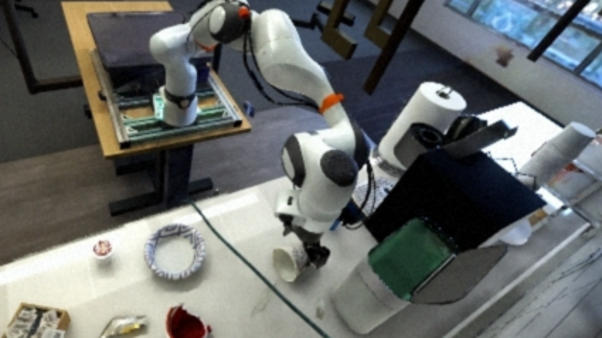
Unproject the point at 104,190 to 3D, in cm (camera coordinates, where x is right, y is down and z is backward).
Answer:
(-115.3, 12.3, -180.5)

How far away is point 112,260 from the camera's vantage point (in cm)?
77.5

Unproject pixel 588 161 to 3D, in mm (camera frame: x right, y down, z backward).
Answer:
(842, -33, -1188)

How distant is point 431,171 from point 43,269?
3.099 feet

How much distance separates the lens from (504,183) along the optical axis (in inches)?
36.05

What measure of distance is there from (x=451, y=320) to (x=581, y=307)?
47.1cm

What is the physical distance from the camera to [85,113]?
2033mm

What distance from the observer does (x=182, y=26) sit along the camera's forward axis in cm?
100.7

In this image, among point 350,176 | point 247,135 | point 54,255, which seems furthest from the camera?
point 247,135

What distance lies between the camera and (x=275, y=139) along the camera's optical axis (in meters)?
2.566

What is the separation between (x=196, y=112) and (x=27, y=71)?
2.309 feet

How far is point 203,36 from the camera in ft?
3.057

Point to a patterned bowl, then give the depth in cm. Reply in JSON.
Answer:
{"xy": [162, 256], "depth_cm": 82.4}

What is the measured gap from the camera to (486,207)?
2.725 feet

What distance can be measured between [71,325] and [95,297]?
0.068m

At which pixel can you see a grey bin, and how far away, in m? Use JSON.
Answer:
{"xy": [422, 273], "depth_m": 0.966}

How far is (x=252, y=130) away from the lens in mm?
2549

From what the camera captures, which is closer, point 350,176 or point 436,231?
point 350,176

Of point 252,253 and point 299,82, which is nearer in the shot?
point 299,82

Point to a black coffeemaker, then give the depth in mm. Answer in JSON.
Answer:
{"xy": [444, 164], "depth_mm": 894}
